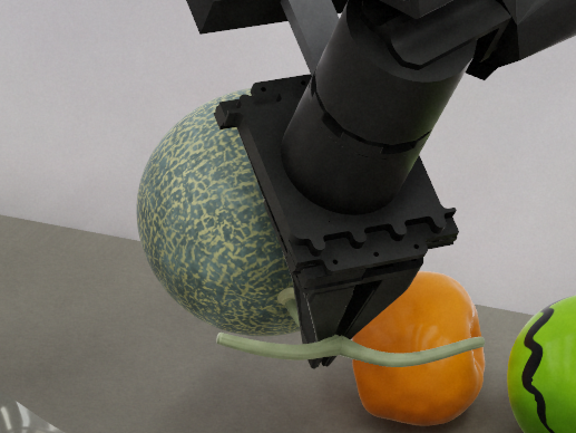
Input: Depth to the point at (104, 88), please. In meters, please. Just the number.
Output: 1.63
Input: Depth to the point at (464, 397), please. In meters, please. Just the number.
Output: 1.42
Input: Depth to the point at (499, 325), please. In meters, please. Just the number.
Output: 1.56
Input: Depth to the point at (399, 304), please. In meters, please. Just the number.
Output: 1.42
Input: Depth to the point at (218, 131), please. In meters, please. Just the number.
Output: 1.30
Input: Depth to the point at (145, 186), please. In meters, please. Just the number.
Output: 1.32
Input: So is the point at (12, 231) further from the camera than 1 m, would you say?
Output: yes
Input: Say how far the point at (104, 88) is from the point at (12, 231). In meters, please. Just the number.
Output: 0.11
